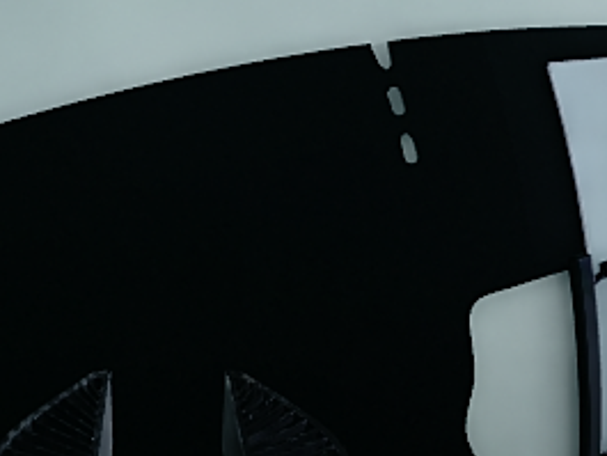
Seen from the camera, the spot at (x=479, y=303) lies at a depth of 0.232 m.
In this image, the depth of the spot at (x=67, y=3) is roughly 0.192 m.
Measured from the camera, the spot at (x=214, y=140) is 0.202 m away.
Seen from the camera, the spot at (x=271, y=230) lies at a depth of 0.206 m.
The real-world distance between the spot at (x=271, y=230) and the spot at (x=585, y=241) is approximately 0.150 m.
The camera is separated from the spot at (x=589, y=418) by 0.237 m.
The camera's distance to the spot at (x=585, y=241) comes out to 0.244 m.
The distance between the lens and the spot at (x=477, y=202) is 0.228 m.
